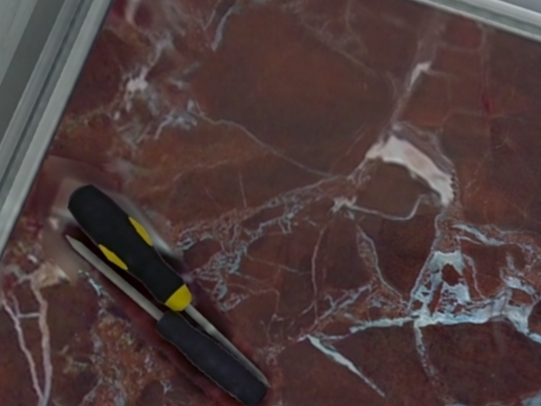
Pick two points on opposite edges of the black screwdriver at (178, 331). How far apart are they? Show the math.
Actual size ≈ 15.7 cm
Endpoints: (66, 237), (261, 400)
Apparent size = sqrt((261 - 66)^2 + (400 - 237)^2) = 254 px
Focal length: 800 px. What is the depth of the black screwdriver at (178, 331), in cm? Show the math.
Depth = focal length * actual size / apparent size = 800 * 15.7 / 254 = 49.4 cm
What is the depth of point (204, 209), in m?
0.52
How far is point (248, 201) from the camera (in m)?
0.53
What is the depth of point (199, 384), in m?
0.49
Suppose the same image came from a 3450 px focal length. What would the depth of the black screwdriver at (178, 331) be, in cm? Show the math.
Depth = focal length * actual size / apparent size = 3450 * 15.7 / 254 = 213.2 cm
